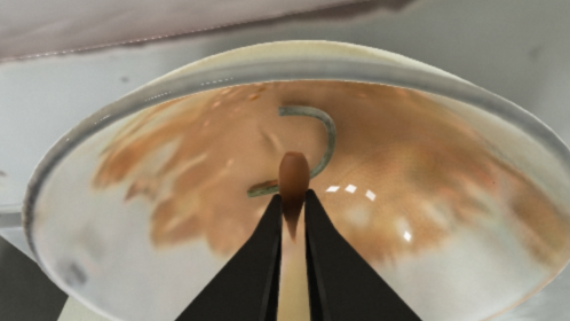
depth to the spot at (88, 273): 13 centimetres
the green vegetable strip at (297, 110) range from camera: 14 centimetres
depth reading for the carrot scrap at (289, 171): 13 centimetres
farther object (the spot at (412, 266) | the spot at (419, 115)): the spot at (412, 266)
